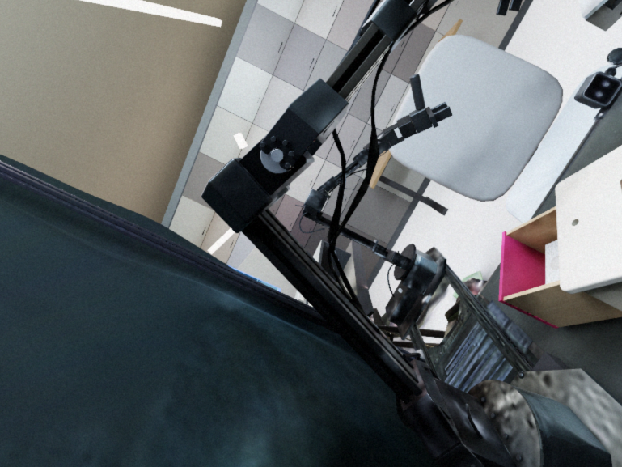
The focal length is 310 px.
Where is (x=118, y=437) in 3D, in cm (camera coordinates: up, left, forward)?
(-22.2, 20.9, 37.8)

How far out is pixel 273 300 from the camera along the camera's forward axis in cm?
64.1

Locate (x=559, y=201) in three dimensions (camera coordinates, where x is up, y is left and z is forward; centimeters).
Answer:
(4.0, -30.2, 36.0)

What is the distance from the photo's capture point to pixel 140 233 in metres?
0.626

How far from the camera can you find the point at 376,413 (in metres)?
0.550

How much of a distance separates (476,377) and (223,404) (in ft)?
1.336

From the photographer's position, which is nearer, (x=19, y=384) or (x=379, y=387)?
(x=19, y=384)

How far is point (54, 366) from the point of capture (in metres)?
0.383

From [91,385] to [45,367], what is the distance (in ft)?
0.170

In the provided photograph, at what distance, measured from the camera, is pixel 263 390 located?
488 mm

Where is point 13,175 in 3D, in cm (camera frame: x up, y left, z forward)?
(11.3, 54.9, 61.5)

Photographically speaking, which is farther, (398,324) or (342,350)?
(398,324)

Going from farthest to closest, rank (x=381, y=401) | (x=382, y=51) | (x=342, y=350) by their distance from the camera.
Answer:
(x=342, y=350), (x=381, y=401), (x=382, y=51)

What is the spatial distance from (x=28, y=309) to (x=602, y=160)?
705mm

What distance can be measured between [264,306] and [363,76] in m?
0.530

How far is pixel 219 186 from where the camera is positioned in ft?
0.755

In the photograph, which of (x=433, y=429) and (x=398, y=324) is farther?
(x=398, y=324)

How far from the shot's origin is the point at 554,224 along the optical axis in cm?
40.1

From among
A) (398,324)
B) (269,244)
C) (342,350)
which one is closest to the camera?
(269,244)

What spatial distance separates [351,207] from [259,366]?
0.344m

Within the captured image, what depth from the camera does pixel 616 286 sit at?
0.282m

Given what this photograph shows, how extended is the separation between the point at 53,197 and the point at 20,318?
0.991 ft

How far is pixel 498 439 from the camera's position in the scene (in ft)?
1.000
